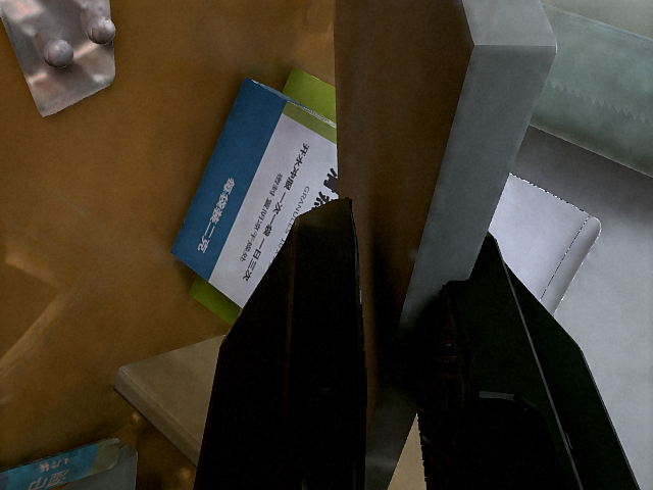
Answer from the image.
* **depth to the blue packet at <89, 454>:** 32.6 cm
* **camera proximity the spot at pixel <147, 369> vs the spot at pixel <464, 243>:** the spot at pixel <464, 243>
* **depth reading for the spot at pixel <418, 307>:** 7.2 cm
* **sensor-to-spot at pixel <329, 471> distance:** 6.2 cm
